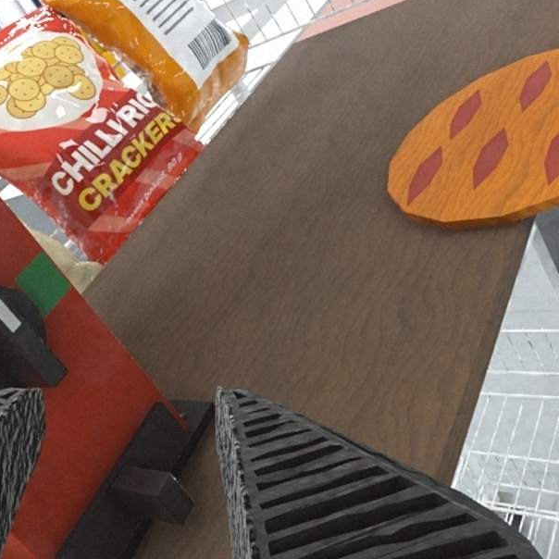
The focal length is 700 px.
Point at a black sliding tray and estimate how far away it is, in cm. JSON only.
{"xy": [134, 481], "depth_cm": 25.0}
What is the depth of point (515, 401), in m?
1.333
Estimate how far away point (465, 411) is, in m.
0.238
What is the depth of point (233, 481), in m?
0.086
